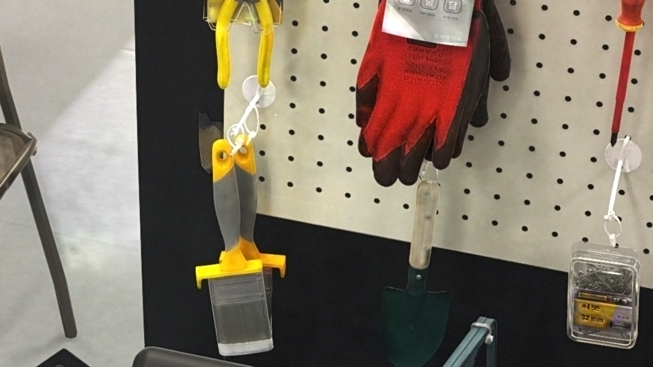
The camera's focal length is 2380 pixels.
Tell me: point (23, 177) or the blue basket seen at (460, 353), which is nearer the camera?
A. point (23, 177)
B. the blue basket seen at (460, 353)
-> B
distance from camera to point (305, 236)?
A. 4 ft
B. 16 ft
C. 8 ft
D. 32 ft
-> C
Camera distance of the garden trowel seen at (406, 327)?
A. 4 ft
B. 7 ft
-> B
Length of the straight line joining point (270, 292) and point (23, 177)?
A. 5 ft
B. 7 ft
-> A
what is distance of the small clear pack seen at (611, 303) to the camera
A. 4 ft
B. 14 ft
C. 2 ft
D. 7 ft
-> D
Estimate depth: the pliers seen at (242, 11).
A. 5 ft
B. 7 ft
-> B
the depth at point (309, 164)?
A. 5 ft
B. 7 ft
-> B
